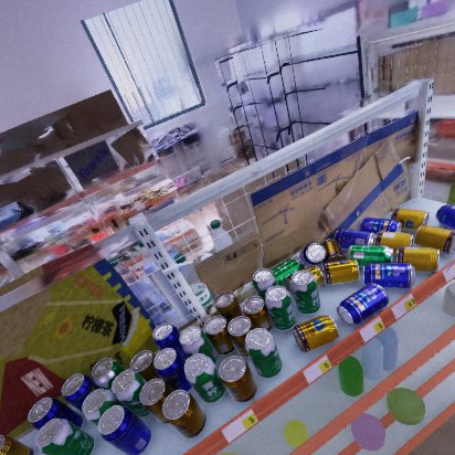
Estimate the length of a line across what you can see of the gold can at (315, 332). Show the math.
Physical size ~ 10.5 cm
Edges: (296, 341), (335, 324)
Size in the image = sqrt((335 - 296)**2 + (341 - 324)**2) = 43 px
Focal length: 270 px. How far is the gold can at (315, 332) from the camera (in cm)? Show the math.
Distance = focal length * physical size / size in the image = 270 * 10.5 / 43 = 65.9 cm
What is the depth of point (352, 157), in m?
0.78
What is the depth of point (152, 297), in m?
0.76
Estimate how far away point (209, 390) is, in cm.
58.8
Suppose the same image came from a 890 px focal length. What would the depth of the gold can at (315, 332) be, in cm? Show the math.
Distance = focal length * physical size / size in the image = 890 * 10.5 / 43 = 217.3 cm
